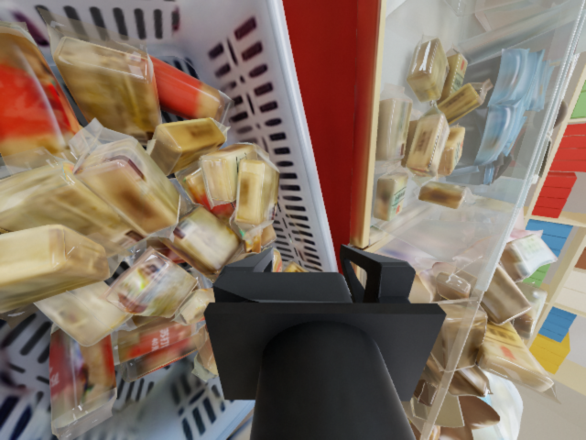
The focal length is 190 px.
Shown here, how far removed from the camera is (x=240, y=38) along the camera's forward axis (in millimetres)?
173

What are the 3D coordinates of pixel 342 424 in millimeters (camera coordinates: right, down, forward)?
(13, 55, 51)

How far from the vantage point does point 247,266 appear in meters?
0.11

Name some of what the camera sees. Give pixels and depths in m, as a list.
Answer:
- yellow wrapped snack (43,268): 0.101 m

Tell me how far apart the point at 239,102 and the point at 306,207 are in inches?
5.65

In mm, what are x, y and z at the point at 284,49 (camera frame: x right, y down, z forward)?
(-7, -144, 160)

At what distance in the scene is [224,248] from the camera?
215 millimetres

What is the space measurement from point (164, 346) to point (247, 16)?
352 millimetres

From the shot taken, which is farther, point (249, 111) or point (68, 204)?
point (249, 111)

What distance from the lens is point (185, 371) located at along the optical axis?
0.28 m

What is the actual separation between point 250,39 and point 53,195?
0.615ft

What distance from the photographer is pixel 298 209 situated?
25.2 centimetres

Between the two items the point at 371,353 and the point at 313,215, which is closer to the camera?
the point at 371,353

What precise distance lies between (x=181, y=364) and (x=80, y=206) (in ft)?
0.92

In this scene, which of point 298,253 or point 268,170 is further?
point 298,253

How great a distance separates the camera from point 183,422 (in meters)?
0.24

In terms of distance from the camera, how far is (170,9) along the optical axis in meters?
0.16

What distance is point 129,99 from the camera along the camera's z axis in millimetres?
148
